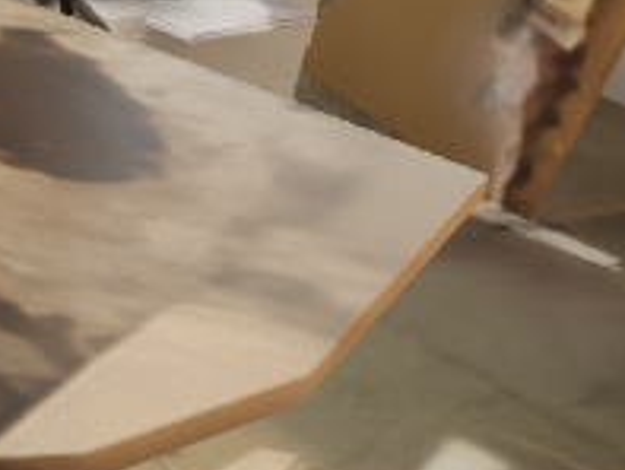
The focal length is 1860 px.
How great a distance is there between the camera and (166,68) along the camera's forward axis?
1278 millimetres

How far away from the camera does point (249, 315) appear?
0.977 m

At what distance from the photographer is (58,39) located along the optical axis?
1.281 m

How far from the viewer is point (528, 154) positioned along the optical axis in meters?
2.960

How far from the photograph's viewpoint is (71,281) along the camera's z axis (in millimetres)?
966

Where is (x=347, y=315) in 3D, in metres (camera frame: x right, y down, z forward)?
(0.018, 0.043, 1.003)

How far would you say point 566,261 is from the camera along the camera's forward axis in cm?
287.5

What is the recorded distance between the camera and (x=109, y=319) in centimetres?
93.8

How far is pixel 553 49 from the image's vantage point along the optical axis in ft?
9.617

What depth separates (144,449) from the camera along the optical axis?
85.7 cm

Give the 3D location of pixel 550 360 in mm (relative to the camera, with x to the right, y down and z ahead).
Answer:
(322, 171, 2585)

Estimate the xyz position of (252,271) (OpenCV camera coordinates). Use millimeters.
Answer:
(-33, 20, 1025)
